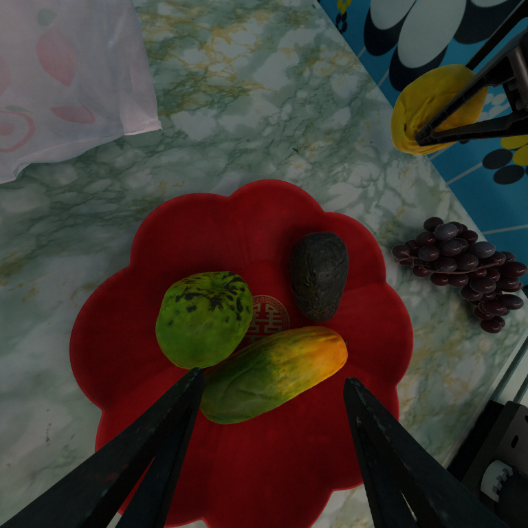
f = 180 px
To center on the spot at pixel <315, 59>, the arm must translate right.
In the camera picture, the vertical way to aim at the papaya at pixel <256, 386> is down.
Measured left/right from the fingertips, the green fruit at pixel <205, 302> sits 4.0 cm left.
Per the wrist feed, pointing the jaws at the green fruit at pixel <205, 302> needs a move up.
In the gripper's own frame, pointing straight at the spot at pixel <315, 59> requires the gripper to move up.
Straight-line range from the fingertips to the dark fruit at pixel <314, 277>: 8.0 cm.
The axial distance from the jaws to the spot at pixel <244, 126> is 20.3 cm.
